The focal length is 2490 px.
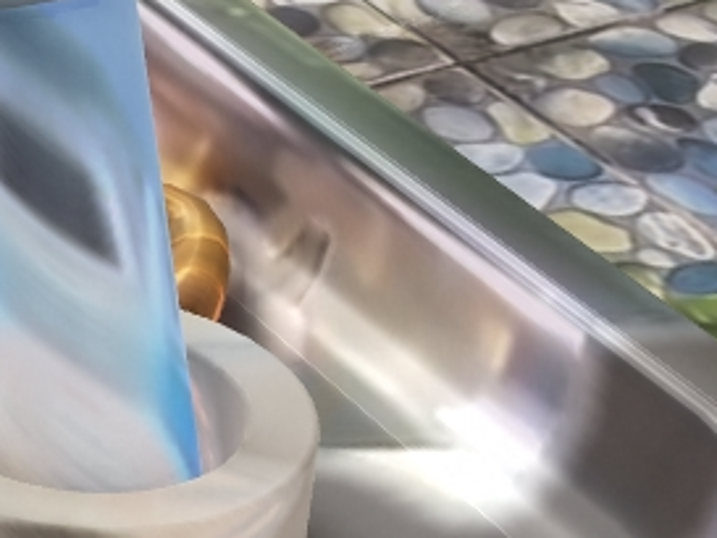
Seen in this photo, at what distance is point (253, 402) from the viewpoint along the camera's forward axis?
0.257m

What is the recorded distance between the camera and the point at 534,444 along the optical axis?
0.905ft

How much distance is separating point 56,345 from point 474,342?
63mm

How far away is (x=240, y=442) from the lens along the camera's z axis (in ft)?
0.851

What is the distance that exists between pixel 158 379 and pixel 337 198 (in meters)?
0.063

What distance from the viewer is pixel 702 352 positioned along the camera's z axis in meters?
0.270

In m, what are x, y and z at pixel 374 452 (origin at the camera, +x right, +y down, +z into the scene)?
(0.002, 0.021, 0.282)

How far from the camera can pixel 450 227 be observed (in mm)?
288

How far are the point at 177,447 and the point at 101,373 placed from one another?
13 mm

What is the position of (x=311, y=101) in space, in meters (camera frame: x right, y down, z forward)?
(-0.006, -0.021, 0.308)

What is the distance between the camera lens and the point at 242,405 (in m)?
0.258

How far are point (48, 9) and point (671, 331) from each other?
0.269ft

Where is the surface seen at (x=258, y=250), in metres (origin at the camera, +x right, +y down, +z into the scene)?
(-0.012, -0.002, 0.307)

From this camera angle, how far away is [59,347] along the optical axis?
0.781 feet

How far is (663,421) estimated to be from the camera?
265mm

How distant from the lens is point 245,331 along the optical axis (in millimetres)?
299

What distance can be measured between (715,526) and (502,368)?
0.035 meters
